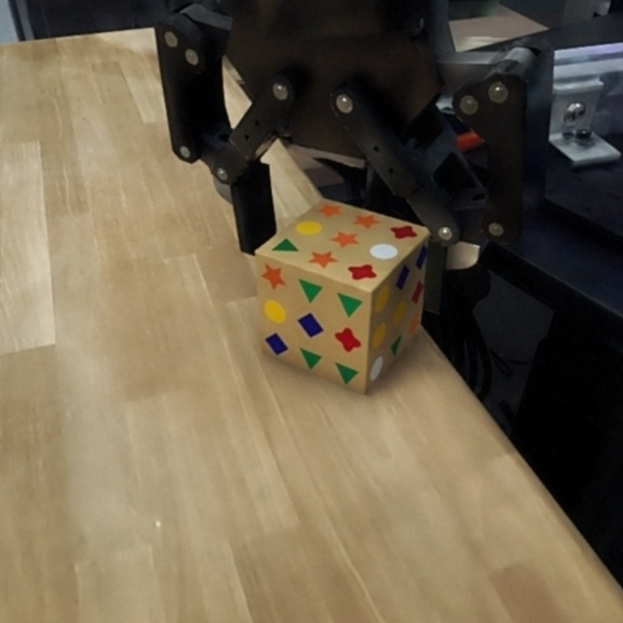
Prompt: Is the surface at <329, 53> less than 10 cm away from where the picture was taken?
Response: Nope.

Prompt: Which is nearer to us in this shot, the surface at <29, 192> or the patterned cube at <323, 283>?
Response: The patterned cube at <323, 283>.

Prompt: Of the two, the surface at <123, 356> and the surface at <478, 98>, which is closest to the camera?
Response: The surface at <478, 98>.

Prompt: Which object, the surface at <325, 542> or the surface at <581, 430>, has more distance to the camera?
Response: The surface at <581, 430>.

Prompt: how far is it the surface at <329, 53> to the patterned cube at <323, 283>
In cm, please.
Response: 8.5 cm.

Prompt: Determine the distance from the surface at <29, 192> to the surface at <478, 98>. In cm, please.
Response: 34.2 cm.

